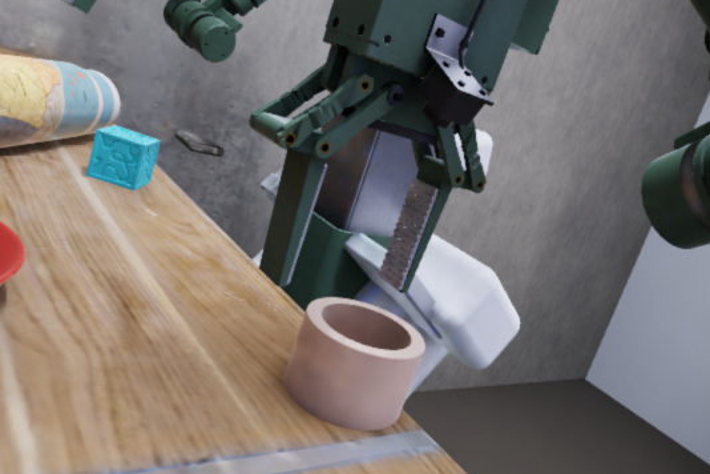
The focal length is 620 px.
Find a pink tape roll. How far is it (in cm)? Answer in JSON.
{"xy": [379, 361], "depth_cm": 35.8}
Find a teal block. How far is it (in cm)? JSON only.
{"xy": [117, 161], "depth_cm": 64.7}
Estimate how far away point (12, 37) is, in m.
1.23
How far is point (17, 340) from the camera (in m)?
0.34
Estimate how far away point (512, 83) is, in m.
2.09
